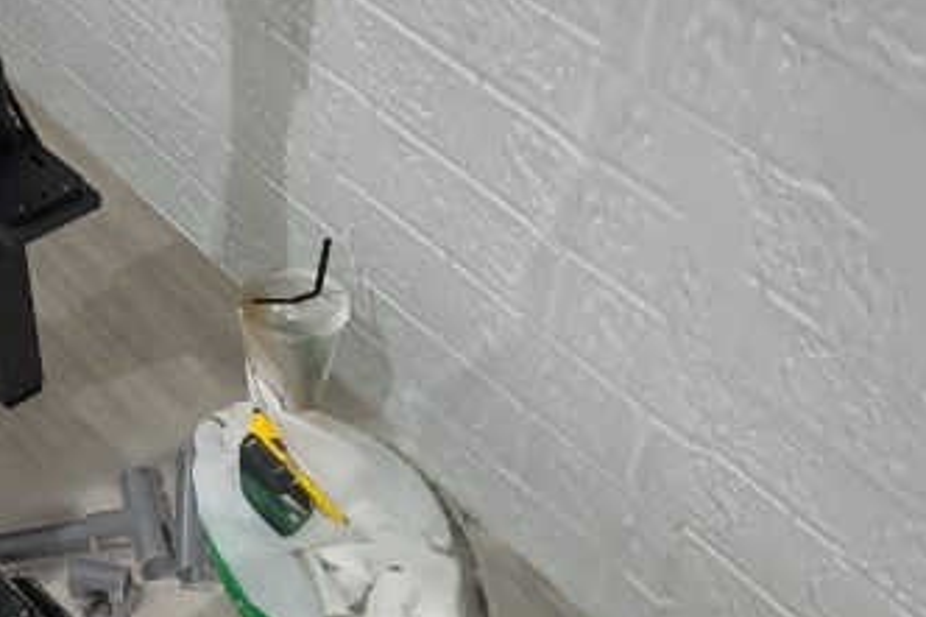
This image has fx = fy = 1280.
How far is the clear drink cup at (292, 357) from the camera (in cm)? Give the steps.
Real span ≈ 12.8 cm
Edges: (292, 268), (292, 412)
Apparent span = 412 - 268 = 144 px
Depth = focal length × real span / apparent span = 1280 × 12.8 / 144 = 113.8 cm
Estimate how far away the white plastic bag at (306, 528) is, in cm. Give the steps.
Real span ≈ 23.7 cm
Edges: (195, 487), (462, 587)
Apparent span = √((462 - 195)² + (587 - 487)²) = 285 px
Depth = focal length × real span / apparent span = 1280 × 23.7 / 285 = 106.4 cm
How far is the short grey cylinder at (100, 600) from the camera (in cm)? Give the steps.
Real span ≈ 4.5 cm
Edges: (70, 595), (125, 604)
Apparent span = √((125 - 70)² + (604 - 595)²) = 56 px
Depth = focal length × real span / apparent span = 1280 × 4.5 / 56 = 102.9 cm
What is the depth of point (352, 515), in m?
1.076
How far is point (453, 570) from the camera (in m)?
1.042
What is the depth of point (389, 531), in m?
1.057
